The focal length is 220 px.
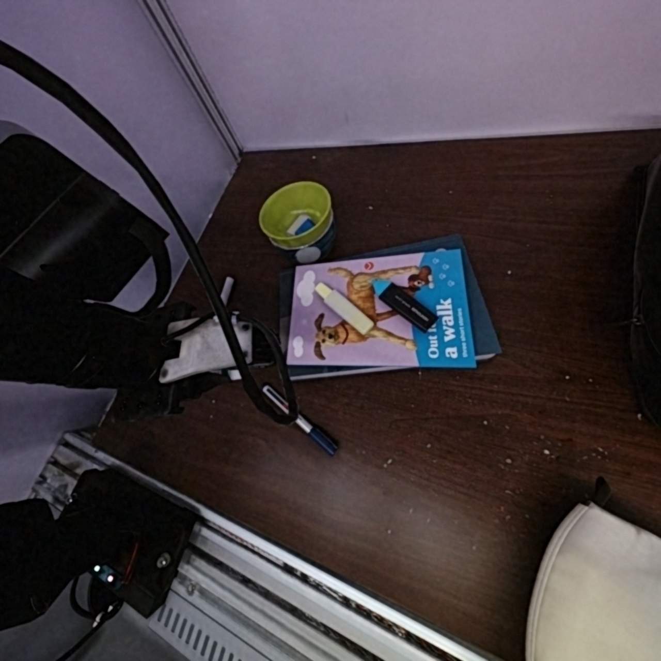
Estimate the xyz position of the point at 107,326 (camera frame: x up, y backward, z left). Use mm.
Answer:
(3, -147, 150)

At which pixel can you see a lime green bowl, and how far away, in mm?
(316, 196), 355 mm

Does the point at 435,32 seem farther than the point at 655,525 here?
Yes

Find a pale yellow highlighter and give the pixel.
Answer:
[348,311]

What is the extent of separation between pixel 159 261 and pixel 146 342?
7.0cm

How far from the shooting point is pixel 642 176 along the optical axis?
12.35 inches

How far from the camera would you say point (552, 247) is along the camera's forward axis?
0.314 meters

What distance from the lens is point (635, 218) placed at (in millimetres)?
303

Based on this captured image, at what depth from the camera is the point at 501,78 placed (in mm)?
363

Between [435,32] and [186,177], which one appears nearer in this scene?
[435,32]

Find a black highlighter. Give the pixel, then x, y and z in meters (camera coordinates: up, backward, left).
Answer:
(404, 307), at (0.028, -0.268, -0.090)

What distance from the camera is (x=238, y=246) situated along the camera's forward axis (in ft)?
1.479

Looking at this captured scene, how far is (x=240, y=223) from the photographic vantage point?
472mm

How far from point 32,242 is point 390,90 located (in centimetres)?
57.4

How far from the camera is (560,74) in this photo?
34.3 centimetres

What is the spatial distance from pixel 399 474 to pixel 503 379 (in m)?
0.174

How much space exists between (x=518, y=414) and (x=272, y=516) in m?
0.324

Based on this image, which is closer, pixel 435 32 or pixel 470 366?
pixel 470 366

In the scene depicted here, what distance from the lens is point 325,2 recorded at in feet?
1.116

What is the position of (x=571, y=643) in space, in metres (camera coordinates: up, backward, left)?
(-0.239, -0.167, -0.184)
